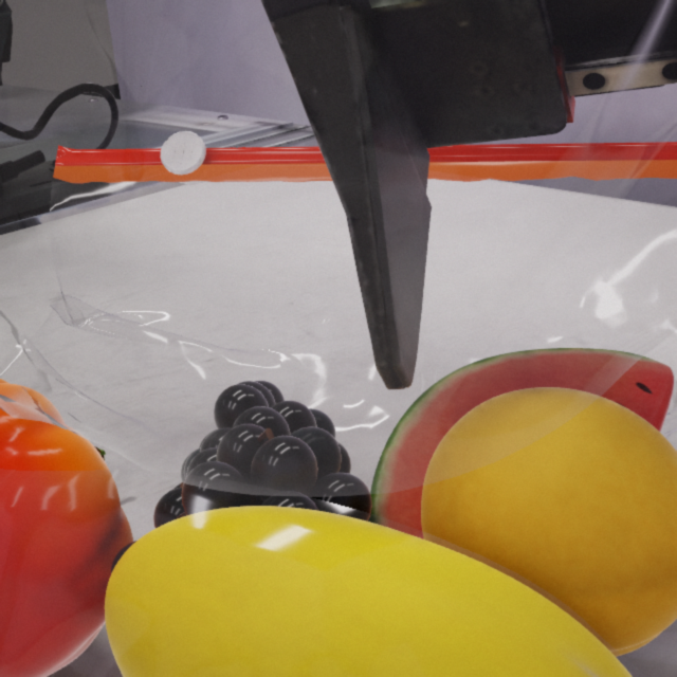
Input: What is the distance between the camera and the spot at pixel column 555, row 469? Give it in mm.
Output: 255 mm
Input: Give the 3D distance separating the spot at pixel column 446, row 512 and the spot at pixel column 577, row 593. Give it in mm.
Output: 32 mm
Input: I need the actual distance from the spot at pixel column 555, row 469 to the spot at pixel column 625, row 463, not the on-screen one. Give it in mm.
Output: 15 mm
